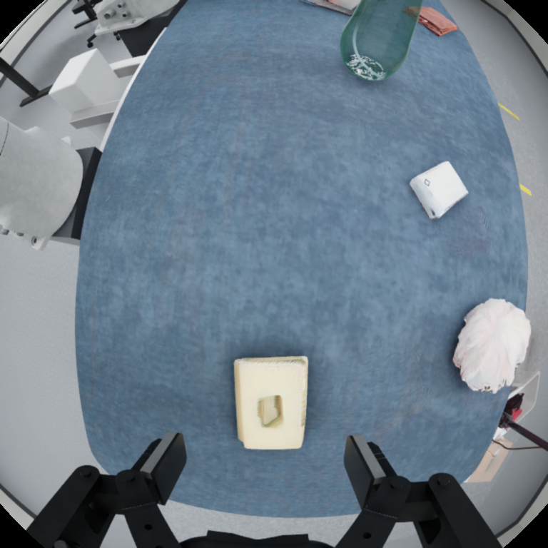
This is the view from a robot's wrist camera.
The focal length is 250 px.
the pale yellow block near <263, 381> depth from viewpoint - 226 millimetres
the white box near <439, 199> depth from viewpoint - 244 millimetres
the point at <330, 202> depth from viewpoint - 262 millimetres
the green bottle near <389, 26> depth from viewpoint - 157 millimetres
